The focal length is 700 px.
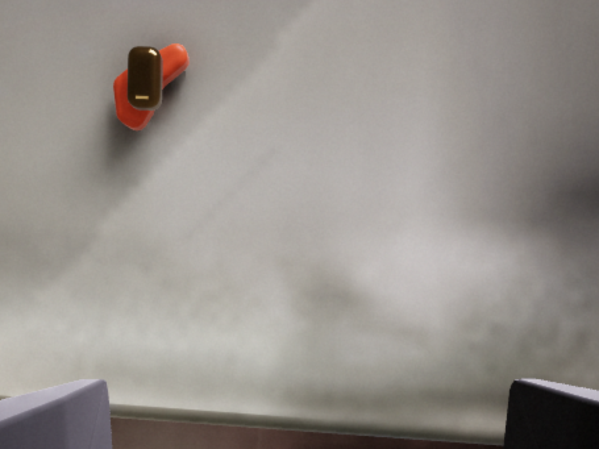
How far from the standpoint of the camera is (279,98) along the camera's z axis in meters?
0.173

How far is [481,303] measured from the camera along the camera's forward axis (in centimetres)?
17.7

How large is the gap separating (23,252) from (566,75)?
14.2cm

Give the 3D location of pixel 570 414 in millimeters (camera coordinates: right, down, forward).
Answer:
(24, 17, 63)

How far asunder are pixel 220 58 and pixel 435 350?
0.296 feet

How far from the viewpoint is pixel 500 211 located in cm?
17.7

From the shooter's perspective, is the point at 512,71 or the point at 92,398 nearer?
the point at 92,398

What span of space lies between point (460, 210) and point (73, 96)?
100mm

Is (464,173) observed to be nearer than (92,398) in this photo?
No

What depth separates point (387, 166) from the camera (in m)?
0.175

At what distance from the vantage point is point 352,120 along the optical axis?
0.573ft

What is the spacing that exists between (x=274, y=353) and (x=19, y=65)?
9.5cm

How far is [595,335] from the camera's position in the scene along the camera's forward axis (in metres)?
0.179

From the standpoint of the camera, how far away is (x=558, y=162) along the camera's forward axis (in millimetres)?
178

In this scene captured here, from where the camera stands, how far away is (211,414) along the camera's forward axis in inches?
6.78

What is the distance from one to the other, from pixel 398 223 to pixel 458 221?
0.60 inches

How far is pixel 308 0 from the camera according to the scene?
17.4cm

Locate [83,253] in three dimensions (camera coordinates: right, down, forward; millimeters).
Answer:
(-53, 7, 170)

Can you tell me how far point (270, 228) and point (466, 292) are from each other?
5.2 centimetres

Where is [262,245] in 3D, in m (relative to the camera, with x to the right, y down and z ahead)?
(-0.009, 0.005, 0.173)

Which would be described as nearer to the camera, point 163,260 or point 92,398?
point 92,398
